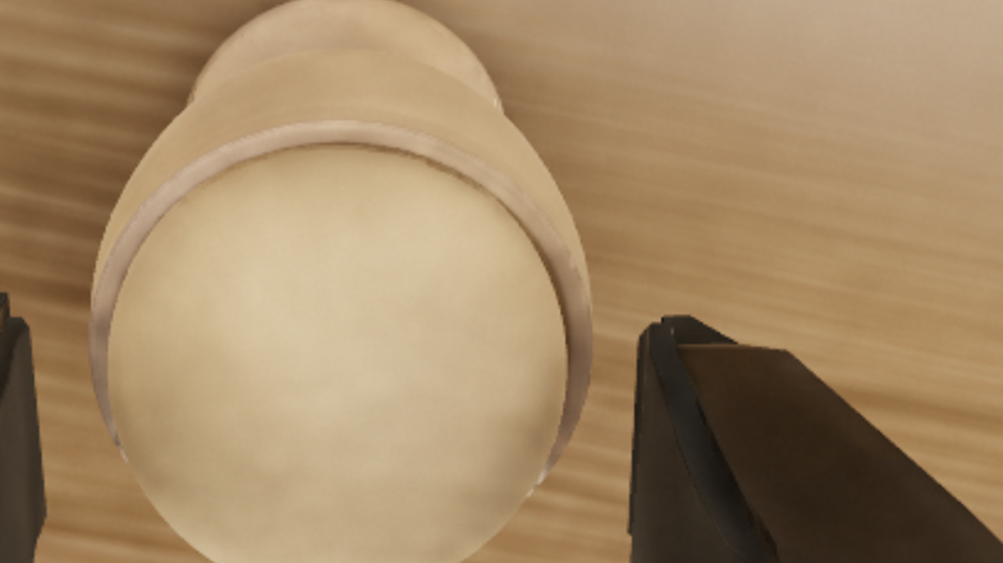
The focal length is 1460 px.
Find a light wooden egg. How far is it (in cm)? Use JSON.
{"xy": [281, 394], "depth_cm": 11.4}
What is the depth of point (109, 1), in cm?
18.1
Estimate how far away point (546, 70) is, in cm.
18.4
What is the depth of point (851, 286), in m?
0.19
